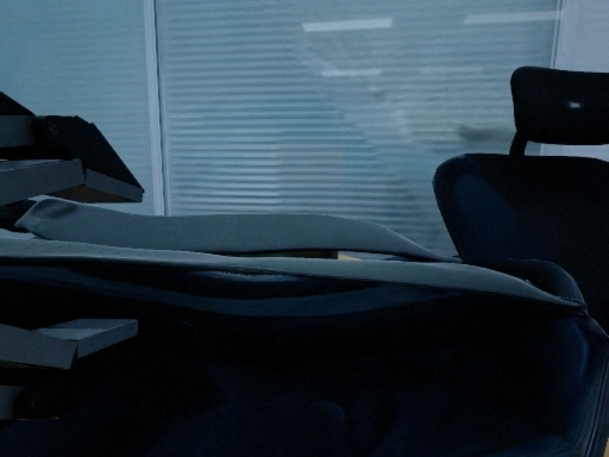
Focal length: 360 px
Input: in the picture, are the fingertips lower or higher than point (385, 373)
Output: Higher.
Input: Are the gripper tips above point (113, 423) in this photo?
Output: Yes.
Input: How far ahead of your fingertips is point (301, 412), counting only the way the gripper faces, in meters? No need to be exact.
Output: 0.02m.
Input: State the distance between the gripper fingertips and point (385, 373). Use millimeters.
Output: 141mm.
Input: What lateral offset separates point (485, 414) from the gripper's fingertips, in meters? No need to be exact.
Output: Right 0.16m.
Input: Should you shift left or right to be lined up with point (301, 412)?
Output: Right.
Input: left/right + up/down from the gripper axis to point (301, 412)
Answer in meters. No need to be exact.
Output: Right 0.08m; down 0.07m.
